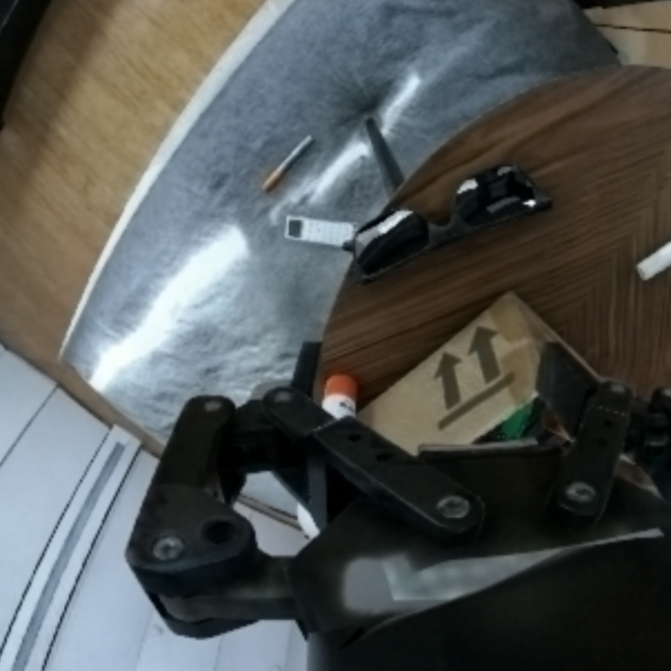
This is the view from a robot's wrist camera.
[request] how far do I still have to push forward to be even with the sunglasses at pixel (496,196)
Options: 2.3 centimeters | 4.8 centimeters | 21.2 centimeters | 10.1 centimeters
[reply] 10.1 centimeters
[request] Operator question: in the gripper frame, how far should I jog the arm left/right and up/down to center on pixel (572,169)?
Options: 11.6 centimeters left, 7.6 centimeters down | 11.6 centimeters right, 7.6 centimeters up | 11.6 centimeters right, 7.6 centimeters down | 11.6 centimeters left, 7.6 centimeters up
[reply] 11.6 centimeters right, 7.6 centimeters up
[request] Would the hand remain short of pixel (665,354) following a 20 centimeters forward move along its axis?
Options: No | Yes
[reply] No
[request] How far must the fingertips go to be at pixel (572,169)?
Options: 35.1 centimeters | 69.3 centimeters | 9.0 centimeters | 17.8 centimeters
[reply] 17.8 centimeters
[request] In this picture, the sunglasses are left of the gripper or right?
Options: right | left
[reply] right
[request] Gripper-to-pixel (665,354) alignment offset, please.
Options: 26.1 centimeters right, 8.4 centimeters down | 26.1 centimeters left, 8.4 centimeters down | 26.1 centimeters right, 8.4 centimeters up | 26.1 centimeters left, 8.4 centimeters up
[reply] 26.1 centimeters right, 8.4 centimeters down
